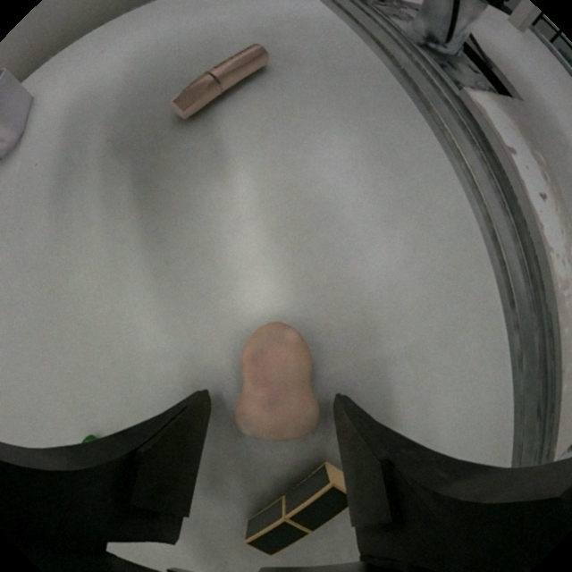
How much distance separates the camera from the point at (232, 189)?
0.142 metres
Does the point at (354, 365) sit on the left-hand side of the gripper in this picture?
Nope
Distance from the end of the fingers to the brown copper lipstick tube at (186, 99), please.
0.183 metres
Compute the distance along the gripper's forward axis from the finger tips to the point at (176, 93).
0.147 metres
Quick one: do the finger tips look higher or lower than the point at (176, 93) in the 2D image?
Lower
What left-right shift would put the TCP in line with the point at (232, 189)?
Left 0.026 metres
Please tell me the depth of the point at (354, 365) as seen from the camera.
0.134 metres
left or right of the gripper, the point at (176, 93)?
Left
